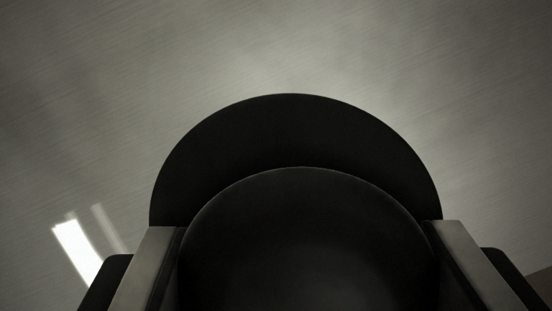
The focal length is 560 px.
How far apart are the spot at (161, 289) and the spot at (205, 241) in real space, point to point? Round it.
1 cm
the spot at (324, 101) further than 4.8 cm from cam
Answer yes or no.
yes
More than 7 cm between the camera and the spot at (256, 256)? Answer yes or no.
yes
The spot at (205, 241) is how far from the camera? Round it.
9 cm
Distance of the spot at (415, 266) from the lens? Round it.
9 cm
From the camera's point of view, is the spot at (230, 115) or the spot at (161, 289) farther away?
the spot at (230, 115)
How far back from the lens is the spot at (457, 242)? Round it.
9 cm
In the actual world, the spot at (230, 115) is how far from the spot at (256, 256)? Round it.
3 cm
